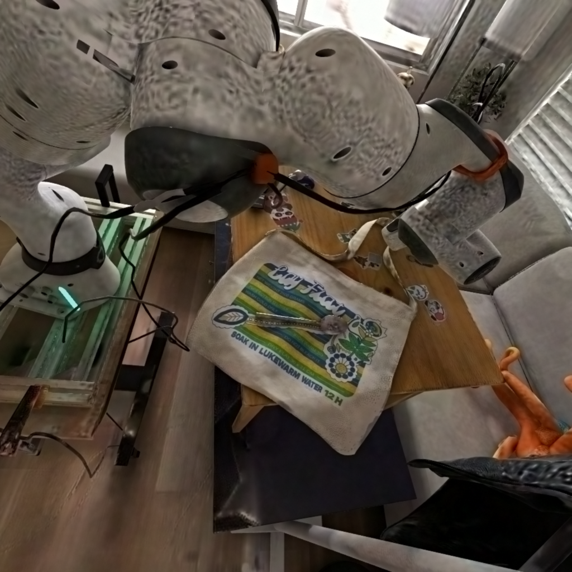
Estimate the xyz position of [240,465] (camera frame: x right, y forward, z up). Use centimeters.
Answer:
(-12.6, 86.0, -49.6)

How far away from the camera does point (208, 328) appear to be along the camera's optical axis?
1.710ft

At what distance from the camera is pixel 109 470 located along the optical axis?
1128mm

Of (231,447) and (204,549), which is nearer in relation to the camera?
(231,447)

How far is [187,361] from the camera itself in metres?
1.41

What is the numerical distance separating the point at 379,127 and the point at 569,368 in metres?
1.37

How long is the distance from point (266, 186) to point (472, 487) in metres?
0.79

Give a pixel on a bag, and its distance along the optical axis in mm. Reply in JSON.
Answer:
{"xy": [352, 384], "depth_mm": 502}

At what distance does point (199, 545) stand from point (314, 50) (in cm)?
139.8

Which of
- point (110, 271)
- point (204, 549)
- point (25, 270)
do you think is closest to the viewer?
point (25, 270)

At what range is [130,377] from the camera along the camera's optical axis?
124.3 cm

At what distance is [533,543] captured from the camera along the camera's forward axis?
1.705 ft

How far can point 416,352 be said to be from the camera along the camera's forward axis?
57.6 centimetres

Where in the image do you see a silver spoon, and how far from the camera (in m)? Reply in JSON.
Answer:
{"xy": [328, 326], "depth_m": 0.552}

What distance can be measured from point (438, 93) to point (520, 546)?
2415mm

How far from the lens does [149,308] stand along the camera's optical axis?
4.954 feet

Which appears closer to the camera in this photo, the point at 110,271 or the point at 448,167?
the point at 448,167

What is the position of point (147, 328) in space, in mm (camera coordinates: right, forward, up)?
(-647, 1452, -200)

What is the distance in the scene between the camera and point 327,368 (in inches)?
20.15
